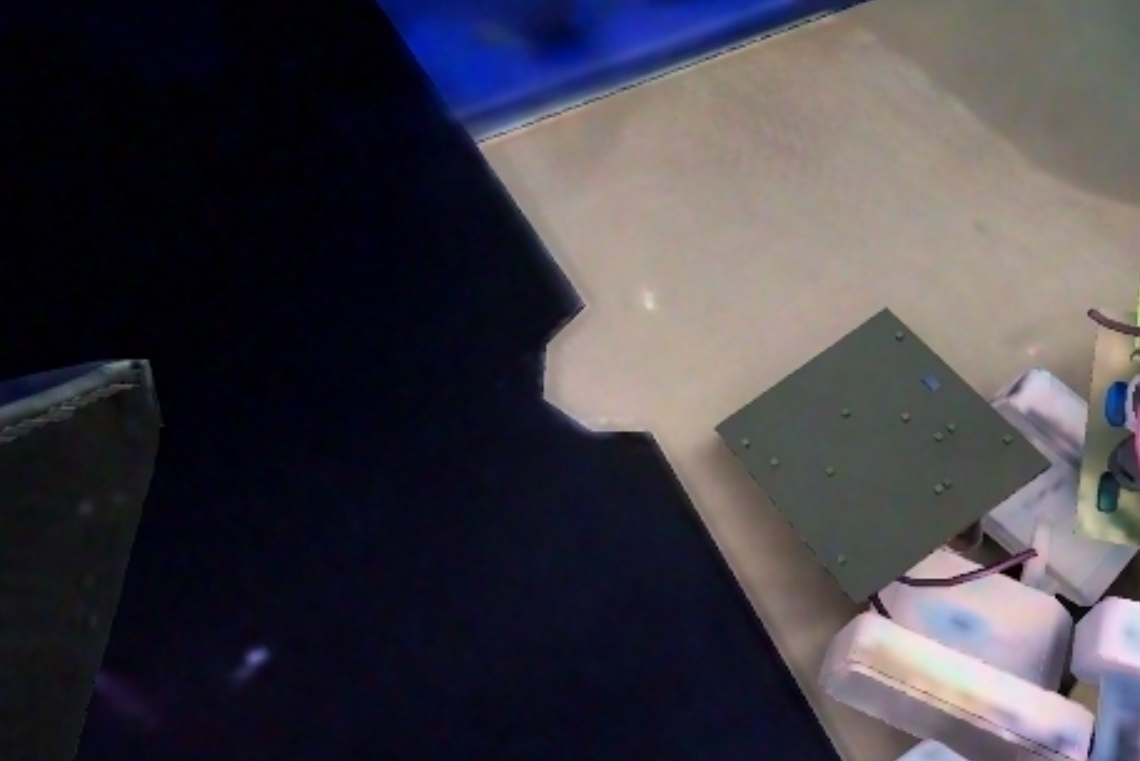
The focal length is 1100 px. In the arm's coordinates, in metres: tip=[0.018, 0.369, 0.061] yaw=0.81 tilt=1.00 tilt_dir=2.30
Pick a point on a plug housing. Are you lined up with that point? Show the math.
Plug housing: at (946, 669)
Spot straight below the gripper: (551, 695)
Offset right in the picture ≈ 0.067 m
Offset up in the picture ≈ 0.002 m
Picture right, in the arm's axes = (cos(yaw), sin(yaw)) = (cos(0.81), sin(0.81)) = (0.689, 0.724)
Picture up, in the arm's axes = (-sin(yaw), cos(yaw)) = (-0.724, 0.689)
Move = offset right × picture right + offset up × picture up = 0.067 × (0.689, 0.724) + 0.002 × (-0.724, 0.689) = (0.045, 0.050) m
Goal = tip + move = (0.018, 0.369) + (0.045, 0.050) = (0.063, 0.419) m
Length of the move = √(0.045² + 0.050²) = 0.067 m
Lined up (within 0.02 m)? 0.067 ≥ 0.02, so no
